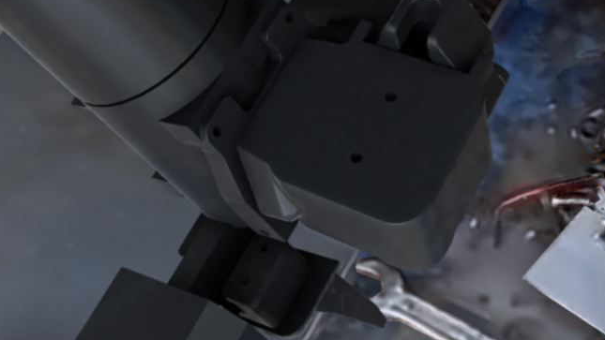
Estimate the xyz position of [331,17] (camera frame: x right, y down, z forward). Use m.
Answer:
(0.010, -0.053, 0.338)

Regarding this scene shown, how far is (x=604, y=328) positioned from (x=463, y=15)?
16.3 centimetres

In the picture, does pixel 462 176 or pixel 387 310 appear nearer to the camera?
pixel 462 176

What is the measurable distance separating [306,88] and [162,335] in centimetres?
8.3

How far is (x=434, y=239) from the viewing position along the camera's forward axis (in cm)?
25.9

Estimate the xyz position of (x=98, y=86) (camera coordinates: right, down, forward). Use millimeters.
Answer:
(-54, -22, 259)

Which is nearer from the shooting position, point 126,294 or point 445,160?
point 445,160

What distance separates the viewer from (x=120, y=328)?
296 millimetres

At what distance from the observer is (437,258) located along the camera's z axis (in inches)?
10.56

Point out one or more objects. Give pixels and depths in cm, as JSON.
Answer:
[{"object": "small flat plate", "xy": [596, 257], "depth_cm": 38.5}]

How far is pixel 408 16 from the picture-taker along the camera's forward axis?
0.874ft

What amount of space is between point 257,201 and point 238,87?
33 millimetres

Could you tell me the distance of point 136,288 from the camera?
11.93 inches

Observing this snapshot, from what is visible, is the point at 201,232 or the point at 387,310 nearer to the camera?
the point at 201,232

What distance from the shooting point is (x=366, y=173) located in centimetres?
25.4

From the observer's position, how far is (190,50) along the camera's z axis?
257mm

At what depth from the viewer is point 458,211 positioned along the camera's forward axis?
26.7 centimetres

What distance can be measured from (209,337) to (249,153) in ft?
0.183
